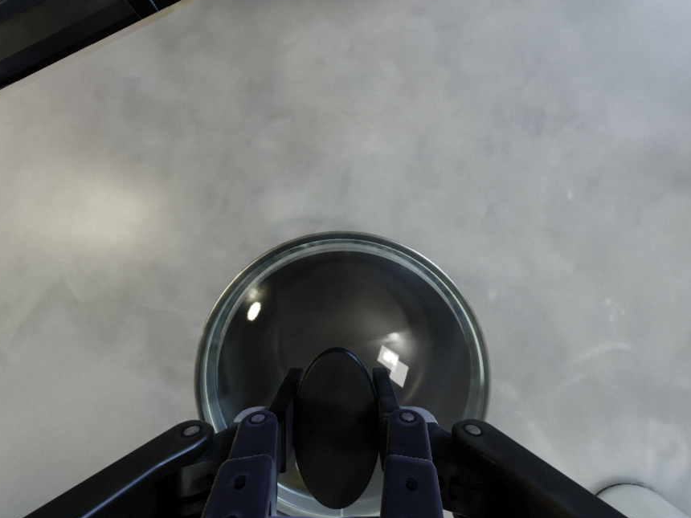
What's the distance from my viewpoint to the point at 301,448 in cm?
Somewhere near 10.5 centimeters.
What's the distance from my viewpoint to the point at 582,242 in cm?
Somewhere near 24.0 centimeters.
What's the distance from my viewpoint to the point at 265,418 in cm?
Somewhere near 8.5 centimeters.
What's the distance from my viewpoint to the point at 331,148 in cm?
Somewhere near 25.1 centimeters.
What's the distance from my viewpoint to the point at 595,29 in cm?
Somewhere near 24.6 centimeters.
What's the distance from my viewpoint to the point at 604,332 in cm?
Somewhere near 23.7 centimeters.
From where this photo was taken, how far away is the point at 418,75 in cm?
Roughly 25.0 centimeters.
